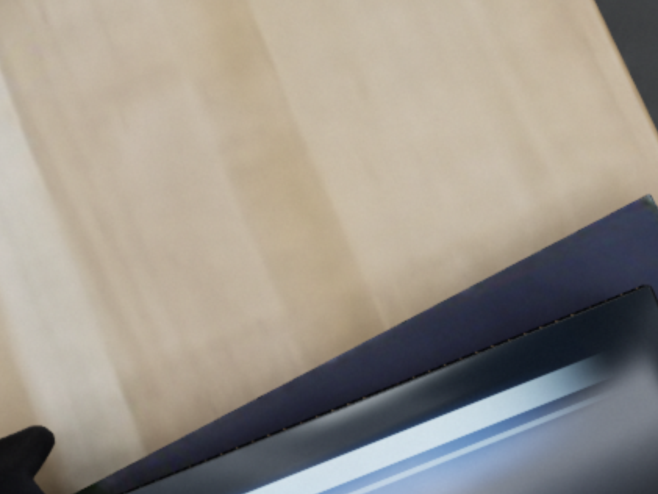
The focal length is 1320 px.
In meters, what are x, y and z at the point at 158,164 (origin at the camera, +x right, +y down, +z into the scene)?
(-0.051, -0.025, 0.401)

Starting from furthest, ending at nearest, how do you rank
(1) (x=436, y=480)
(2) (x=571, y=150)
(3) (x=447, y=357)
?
(2) (x=571, y=150)
(3) (x=447, y=357)
(1) (x=436, y=480)

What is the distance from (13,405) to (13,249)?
0.047m

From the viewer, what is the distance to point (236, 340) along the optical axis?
38.8 centimetres

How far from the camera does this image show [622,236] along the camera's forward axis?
360mm

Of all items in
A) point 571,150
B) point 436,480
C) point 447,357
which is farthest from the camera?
point 571,150

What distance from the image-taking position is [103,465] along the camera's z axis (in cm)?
38.6

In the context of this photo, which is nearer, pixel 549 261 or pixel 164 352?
pixel 549 261

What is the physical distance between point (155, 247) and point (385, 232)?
0.069 m

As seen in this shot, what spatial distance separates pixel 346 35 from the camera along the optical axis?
40.1cm

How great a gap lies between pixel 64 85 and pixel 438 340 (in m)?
0.143

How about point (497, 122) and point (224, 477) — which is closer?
point (224, 477)

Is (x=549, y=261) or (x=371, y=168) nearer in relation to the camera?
(x=549, y=261)

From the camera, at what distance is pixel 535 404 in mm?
317

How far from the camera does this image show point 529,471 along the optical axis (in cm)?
31.4

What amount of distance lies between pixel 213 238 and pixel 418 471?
111mm

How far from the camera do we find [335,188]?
39.3 cm

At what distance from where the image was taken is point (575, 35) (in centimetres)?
39.3

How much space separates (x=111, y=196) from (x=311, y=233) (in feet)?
0.205

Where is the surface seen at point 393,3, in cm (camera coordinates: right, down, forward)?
(1.9, -7.4, 40.1)

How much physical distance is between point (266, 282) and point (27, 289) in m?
0.073

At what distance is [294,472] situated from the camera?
323 millimetres

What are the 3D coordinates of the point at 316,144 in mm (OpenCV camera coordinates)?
(-4, -31, 396)
